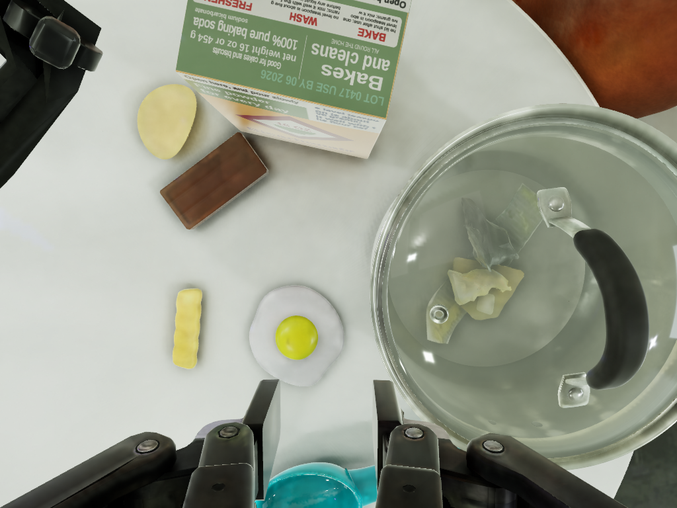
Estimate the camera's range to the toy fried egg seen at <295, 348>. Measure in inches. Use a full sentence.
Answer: From the viewpoint of this photo, the toy fried egg seen at <295, 348> is 11.7 in away.
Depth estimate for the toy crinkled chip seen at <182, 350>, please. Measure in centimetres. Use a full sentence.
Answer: From the lens, the toy crinkled chip seen at <182, 350> is about 29.8 cm away.
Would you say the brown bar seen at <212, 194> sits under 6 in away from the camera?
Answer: no
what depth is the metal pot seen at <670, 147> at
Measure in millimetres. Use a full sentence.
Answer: From the viewpoint of this photo, the metal pot seen at <670, 147> is 200 mm away.
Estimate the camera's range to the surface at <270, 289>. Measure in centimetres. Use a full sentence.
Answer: The surface at <270, 289> is at a depth of 30.5 cm.
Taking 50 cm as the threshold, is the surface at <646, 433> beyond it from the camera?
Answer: no
